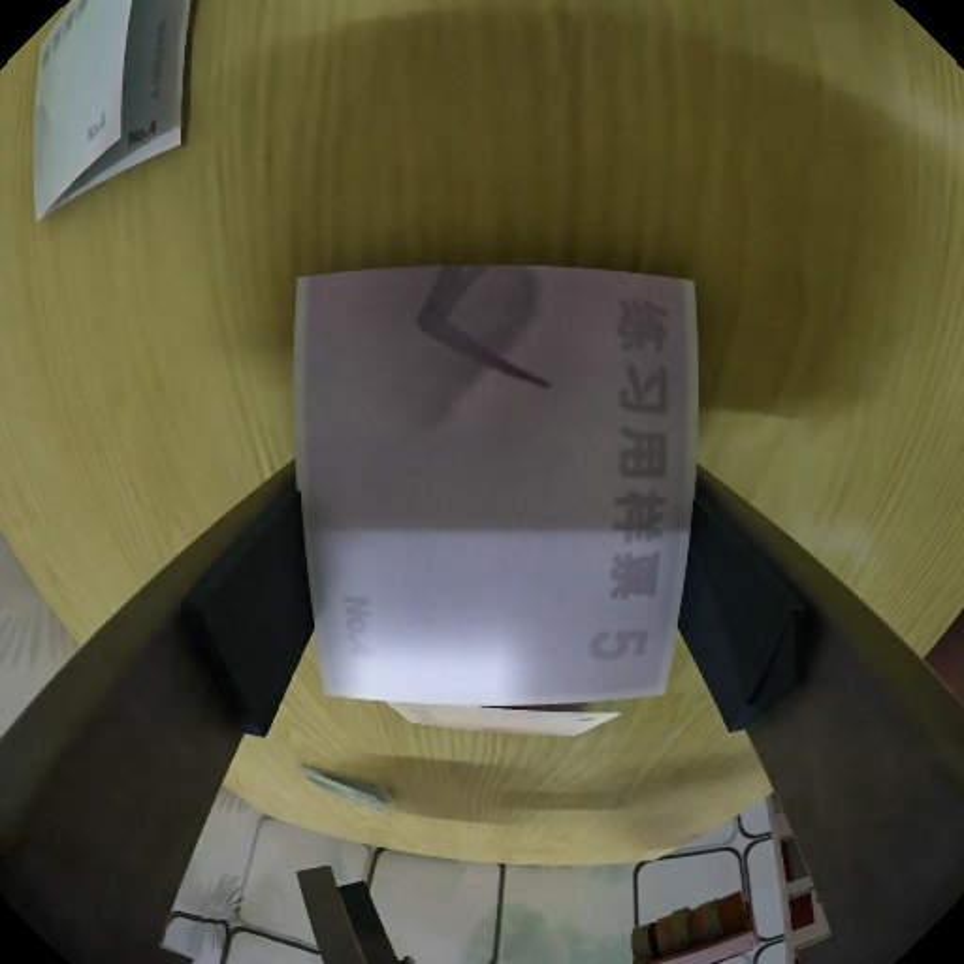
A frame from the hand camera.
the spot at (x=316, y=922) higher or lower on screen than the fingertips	lower
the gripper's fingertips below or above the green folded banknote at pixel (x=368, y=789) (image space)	above
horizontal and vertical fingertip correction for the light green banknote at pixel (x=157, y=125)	left by 3 inches / up by 4 inches
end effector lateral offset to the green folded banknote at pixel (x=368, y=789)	left by 3 inches
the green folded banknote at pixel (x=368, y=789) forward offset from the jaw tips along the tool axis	3 inches
